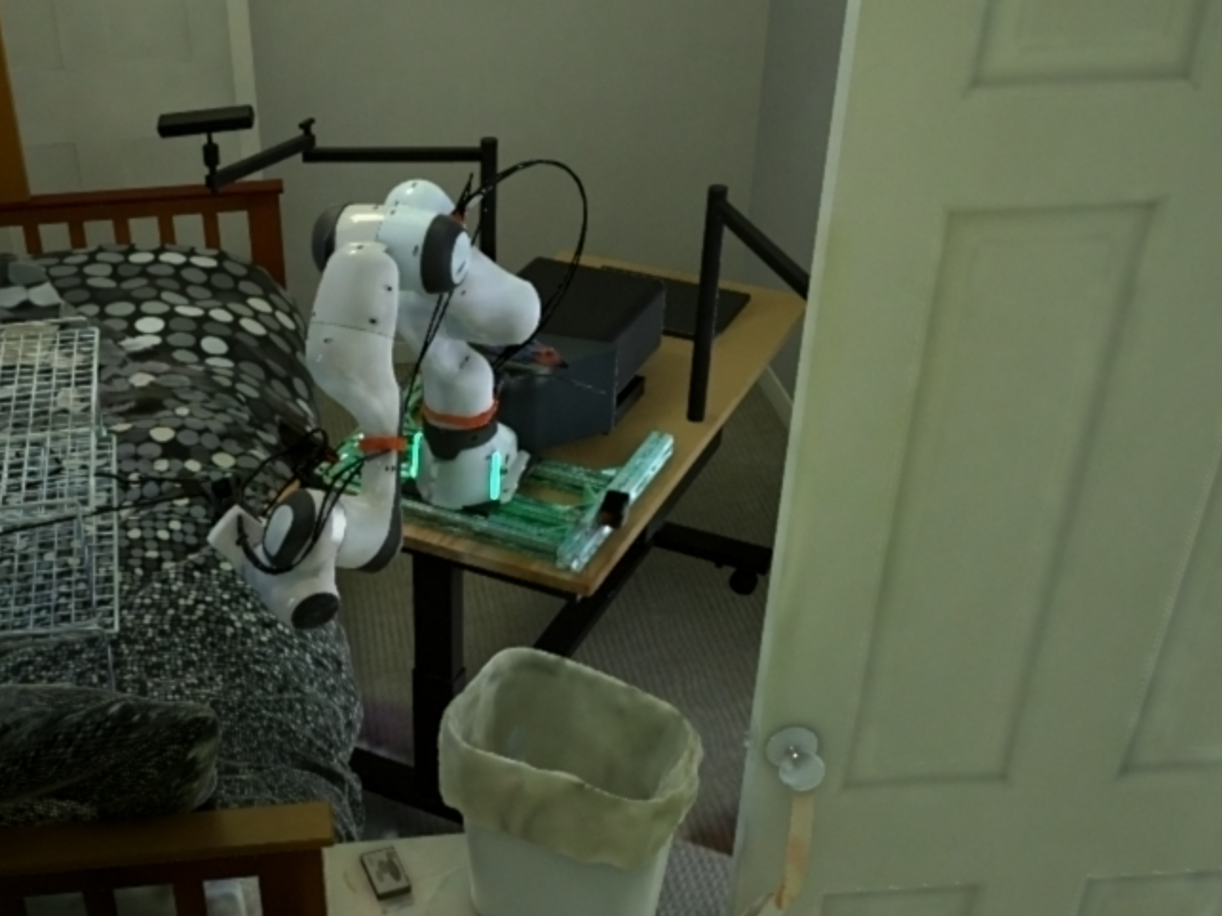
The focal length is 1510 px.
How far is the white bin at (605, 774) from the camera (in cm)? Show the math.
True span: about 26.8 cm
Edges: (439, 760), (670, 841)
Span in the image = sqrt((670 - 439)^2 + (841 - 760)^2) = 245 px
Depth = focal length * true span / span in the image = 1510 * 26.8 / 245 = 165.2 cm
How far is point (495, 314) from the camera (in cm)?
226.8
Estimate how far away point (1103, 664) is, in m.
1.82
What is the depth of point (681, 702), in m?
3.21
